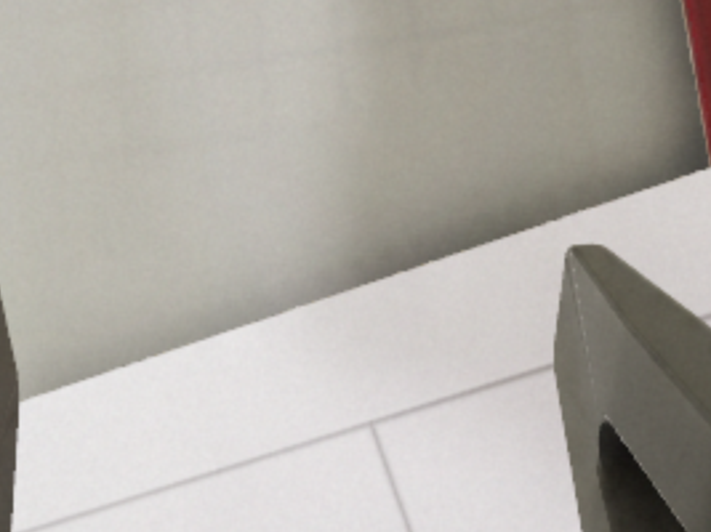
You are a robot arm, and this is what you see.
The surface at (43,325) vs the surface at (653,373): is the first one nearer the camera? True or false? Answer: False
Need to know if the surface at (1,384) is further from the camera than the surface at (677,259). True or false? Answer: False
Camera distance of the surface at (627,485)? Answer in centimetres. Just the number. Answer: 10.3
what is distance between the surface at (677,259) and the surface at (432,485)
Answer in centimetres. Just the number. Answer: 4.7
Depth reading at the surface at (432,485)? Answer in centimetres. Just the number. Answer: 18.9
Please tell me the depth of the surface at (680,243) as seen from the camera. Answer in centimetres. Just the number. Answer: 18.2
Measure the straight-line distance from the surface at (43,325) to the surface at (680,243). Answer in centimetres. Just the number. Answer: 10.5
